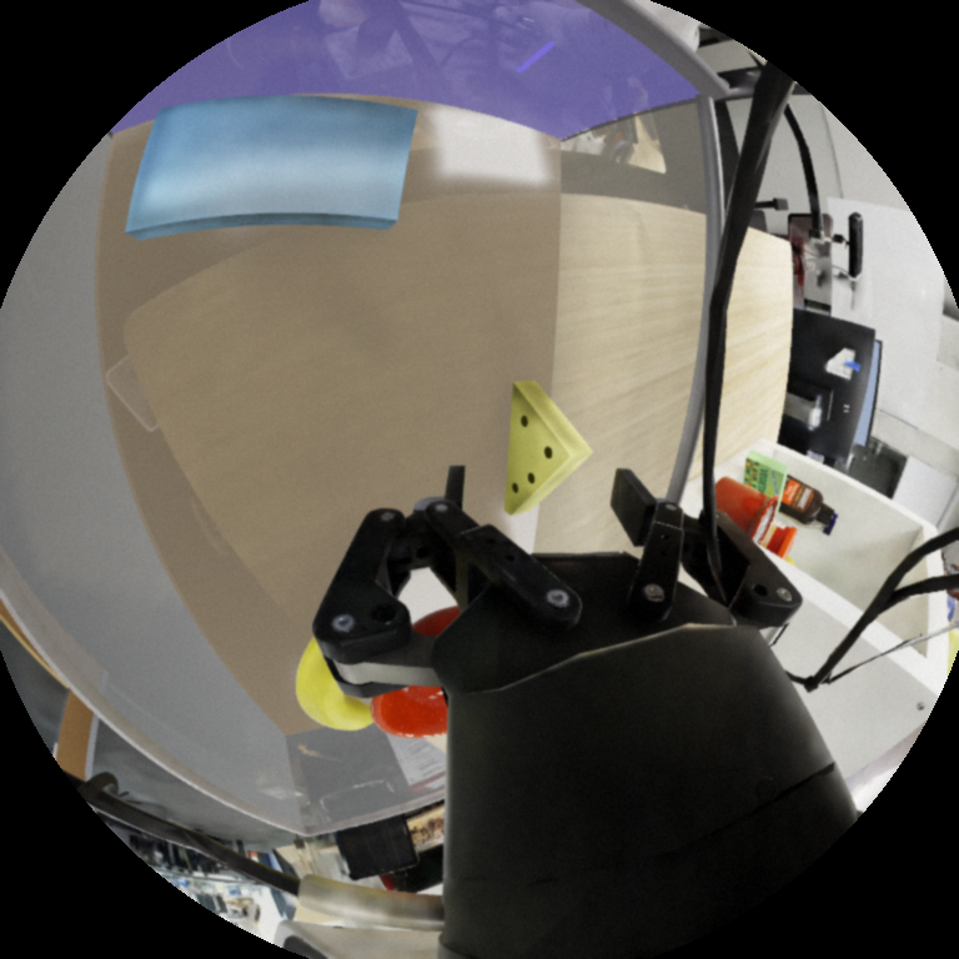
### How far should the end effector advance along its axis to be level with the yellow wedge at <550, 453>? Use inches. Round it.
1 inch.

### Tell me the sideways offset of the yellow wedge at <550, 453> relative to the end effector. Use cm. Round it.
1 centimetre right.

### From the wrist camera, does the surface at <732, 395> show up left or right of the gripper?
Right.

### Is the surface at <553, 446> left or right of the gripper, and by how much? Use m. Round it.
0.01 metres right.

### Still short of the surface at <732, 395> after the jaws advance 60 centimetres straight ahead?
No.

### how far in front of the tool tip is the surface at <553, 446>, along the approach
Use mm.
23 millimetres.

